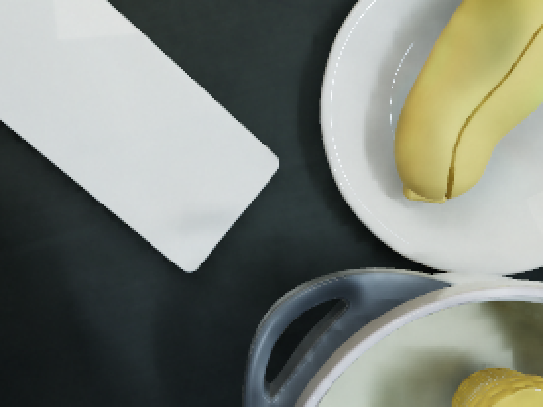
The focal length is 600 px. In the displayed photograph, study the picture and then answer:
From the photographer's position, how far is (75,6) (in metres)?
0.190

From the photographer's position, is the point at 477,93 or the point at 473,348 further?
the point at 473,348

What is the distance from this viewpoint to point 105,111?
19.0 centimetres

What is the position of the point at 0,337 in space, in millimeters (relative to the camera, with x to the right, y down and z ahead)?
(-88, 44, 202)

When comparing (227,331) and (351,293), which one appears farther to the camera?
(227,331)

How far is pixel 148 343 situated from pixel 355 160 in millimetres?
89

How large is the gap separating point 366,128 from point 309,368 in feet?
0.251

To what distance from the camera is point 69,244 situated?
199mm

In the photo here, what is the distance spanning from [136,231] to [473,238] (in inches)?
4.09

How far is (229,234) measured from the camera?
0.643ft

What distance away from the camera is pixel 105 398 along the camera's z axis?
0.201m

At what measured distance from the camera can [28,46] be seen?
0.190 meters

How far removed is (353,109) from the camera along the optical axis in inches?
7.19

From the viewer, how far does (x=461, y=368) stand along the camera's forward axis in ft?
0.629

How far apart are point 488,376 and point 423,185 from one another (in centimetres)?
6.2

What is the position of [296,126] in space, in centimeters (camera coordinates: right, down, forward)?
(0.8, -2.5, 19.3)
